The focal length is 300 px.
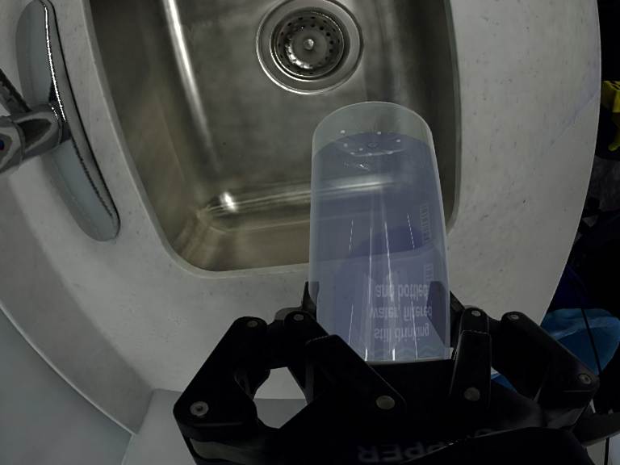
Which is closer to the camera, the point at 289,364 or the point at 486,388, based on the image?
the point at 486,388

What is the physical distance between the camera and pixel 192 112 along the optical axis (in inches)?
12.91

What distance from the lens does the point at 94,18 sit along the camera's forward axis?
0.535 ft

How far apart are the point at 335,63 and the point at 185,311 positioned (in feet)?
1.081

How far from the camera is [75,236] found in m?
0.263

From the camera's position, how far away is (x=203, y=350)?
0.349m

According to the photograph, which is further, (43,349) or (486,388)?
(43,349)

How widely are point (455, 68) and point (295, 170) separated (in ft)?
0.790

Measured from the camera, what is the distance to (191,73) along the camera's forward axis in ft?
1.003

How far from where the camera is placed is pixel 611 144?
0.779ft

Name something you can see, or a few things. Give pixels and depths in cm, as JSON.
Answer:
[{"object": "faucet base plate", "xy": [45, 77], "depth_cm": 15.4}, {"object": "sink drain strainer", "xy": [304, 43], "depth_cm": 29.5}]

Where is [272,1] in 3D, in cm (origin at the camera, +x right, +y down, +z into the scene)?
(-4.2, -25.7, 26.0)

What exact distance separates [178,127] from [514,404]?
0.377m

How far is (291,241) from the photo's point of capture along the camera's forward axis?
0.325 m

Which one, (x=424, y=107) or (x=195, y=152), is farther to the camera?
(x=195, y=152)

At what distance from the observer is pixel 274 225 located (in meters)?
0.366

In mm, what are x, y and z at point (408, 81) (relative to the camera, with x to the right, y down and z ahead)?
(110, -169, 294)

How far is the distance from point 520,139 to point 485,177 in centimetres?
4.3
